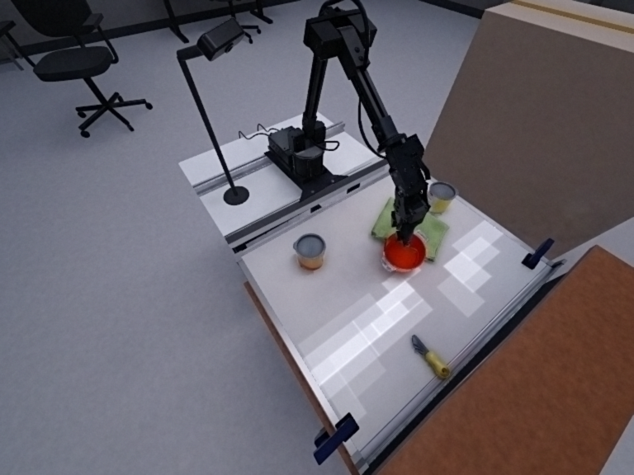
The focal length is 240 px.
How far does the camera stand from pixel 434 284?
53.8cm

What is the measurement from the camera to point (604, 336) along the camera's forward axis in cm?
38.7

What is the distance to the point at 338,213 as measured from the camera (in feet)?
2.14

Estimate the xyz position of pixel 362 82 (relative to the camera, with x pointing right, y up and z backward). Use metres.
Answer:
(0.069, 0.236, -0.366)

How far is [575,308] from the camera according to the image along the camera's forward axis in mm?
412

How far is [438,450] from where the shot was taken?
1.021ft

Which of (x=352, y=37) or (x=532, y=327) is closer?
(x=352, y=37)

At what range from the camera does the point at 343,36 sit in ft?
1.17

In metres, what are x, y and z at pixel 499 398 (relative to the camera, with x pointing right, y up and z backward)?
(0.259, -0.228, -0.342)

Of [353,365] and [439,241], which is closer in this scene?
[353,365]

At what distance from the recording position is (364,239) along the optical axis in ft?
1.99

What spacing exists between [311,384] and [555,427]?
1.138 feet

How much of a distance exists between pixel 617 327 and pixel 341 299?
45.6 centimetres

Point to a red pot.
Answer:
[395, 257]

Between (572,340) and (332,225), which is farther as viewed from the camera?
(332,225)

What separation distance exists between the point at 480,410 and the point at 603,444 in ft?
0.49

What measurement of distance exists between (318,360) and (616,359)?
1.527 ft

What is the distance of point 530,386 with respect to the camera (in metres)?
0.35
